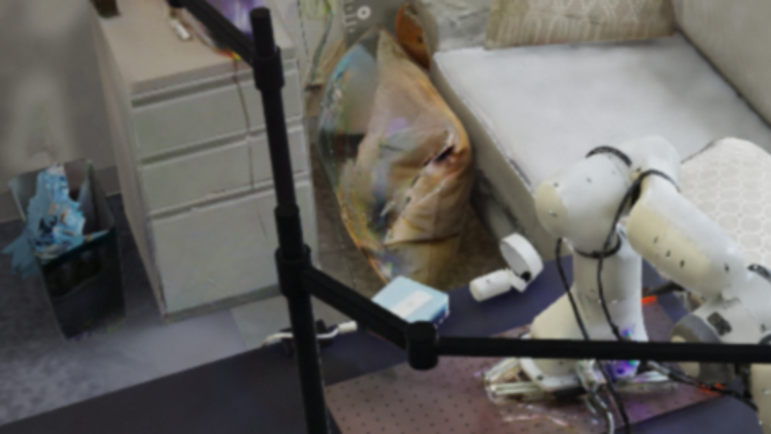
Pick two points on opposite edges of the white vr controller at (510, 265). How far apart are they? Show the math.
Actual span: about 13.4 cm
Opposite edges: (480, 301), (530, 244)
Span in pixels = sqrt((530 - 480)^2 + (301 - 244)^2) = 76 px
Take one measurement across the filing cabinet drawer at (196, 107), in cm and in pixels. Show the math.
Actual span: about 13.9 cm
Opposite edges: (190, 80), (203, 138)
Span in pixels = sqrt((203 - 190)^2 + (138 - 80)^2) = 59 px
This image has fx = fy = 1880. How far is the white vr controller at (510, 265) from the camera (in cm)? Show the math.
Distance = focal length * actual span / span in pixels = 1880 * 13.4 / 76 = 331.5 cm
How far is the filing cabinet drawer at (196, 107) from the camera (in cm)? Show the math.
Distance = focal length * actual span / span in pixels = 1880 * 13.9 / 59 = 442.9 cm
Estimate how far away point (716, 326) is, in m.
2.76
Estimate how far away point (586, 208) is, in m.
2.90
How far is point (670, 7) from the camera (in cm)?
460.0
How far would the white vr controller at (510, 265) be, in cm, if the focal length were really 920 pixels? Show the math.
Distance = focal length * actual span / span in pixels = 920 * 13.4 / 76 = 162.2 cm
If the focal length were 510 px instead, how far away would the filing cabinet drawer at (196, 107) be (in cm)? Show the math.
Distance = focal length * actual span / span in pixels = 510 * 13.9 / 59 = 120.2 cm
